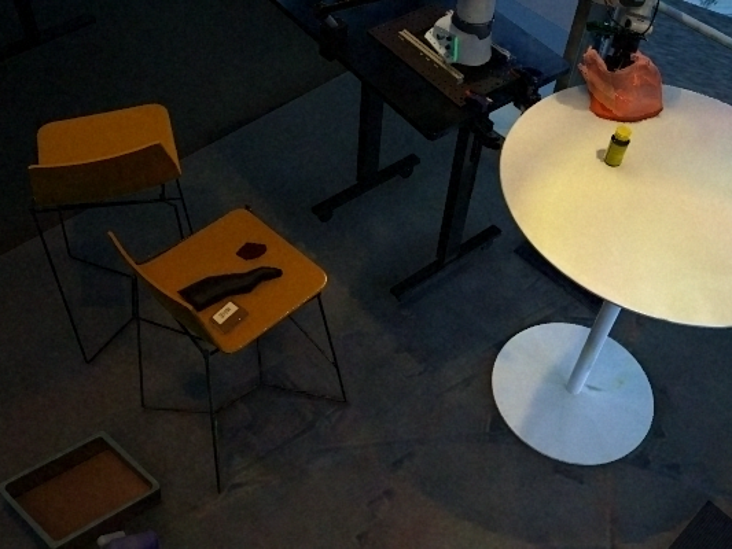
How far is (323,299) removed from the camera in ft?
10.434

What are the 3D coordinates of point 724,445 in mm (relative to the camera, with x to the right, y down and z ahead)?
(1275, 608, 2857)

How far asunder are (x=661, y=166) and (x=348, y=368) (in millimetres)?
1339

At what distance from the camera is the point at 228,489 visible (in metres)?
2.675

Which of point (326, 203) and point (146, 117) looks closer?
point (146, 117)

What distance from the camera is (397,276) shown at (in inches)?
128.79

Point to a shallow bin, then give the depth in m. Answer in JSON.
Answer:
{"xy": [106, 483], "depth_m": 2.664}

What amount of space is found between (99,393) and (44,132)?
3.000 ft

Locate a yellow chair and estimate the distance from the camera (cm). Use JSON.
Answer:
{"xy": [284, 290], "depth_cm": 229.6}

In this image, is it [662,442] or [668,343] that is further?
[668,343]

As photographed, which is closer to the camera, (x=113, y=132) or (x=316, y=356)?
(x=113, y=132)

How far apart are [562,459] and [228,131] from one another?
209.6 cm

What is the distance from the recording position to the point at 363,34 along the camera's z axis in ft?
8.656

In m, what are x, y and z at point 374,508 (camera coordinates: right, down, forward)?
(0.027, 0.767, 2.655)

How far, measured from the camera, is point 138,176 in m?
2.407

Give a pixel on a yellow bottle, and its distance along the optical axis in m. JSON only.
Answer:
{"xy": [615, 150], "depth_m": 2.142}

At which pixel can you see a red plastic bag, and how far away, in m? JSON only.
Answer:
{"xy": [629, 96], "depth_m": 2.260}

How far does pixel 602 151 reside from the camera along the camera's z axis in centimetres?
222.7

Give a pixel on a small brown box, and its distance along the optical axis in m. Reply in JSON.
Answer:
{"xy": [230, 312], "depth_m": 2.226}

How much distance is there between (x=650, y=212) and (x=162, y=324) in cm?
183.1

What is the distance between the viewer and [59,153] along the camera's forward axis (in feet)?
8.597

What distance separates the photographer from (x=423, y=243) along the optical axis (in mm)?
3389
